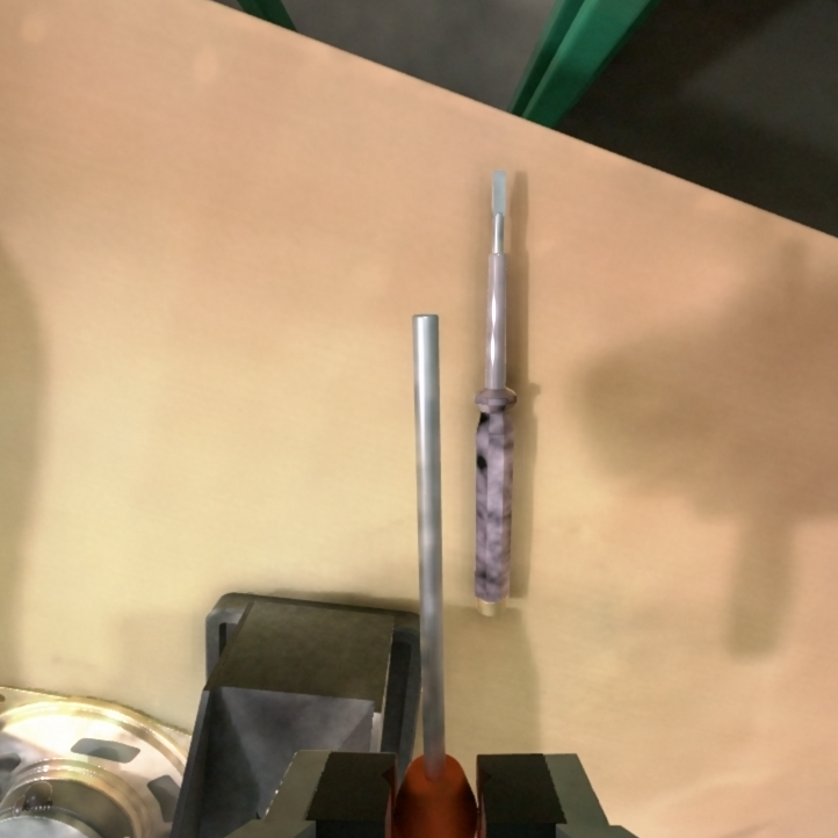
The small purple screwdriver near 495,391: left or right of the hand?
right
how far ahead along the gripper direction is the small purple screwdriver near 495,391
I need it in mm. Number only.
69
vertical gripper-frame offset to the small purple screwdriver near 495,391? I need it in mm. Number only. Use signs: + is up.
69
